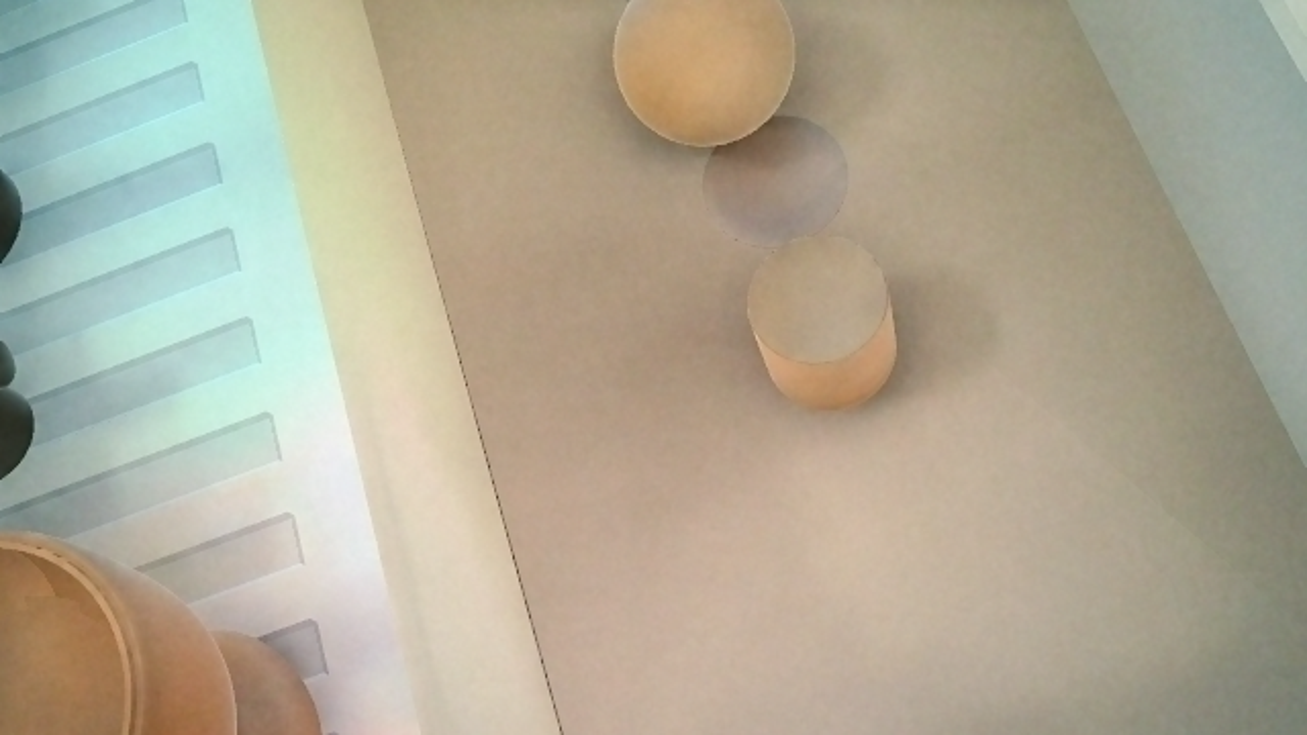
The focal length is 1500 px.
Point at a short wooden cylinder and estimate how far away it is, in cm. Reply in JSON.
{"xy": [819, 319], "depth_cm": 29.9}
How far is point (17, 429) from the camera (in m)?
0.249
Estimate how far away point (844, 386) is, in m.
0.310
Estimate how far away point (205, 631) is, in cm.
19.5
